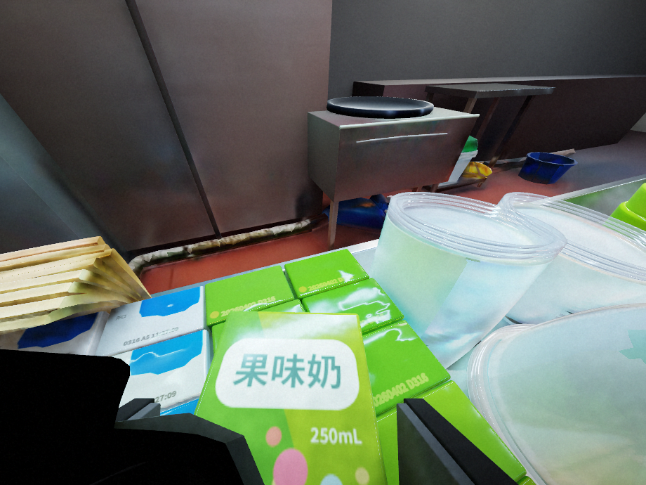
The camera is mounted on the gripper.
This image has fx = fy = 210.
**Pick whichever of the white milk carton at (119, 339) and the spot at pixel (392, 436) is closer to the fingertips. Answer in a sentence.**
Looking at the white milk carton at (119, 339) and the spot at pixel (392, 436), the one closer to the robot's fingers is the spot at pixel (392, 436).

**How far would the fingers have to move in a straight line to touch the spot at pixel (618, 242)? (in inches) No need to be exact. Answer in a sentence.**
The spot at pixel (618, 242) is located 14 inches from the end effector's fingertips.

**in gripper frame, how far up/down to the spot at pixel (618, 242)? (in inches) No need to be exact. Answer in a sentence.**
For the arm to point straight at the spot at pixel (618, 242), its up/down shift in the tool frame is 4 inches up.

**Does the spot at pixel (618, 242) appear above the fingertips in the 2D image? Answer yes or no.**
Yes.

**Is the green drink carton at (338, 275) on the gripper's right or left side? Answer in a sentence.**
Measured against the claw, the green drink carton at (338, 275) lies right.

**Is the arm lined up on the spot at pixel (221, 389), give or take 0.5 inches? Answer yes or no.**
No

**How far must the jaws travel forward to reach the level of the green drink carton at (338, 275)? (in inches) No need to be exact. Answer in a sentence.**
Looking down the gripper's axis, the fingertips are behind the green drink carton at (338, 275) by 4 inches.

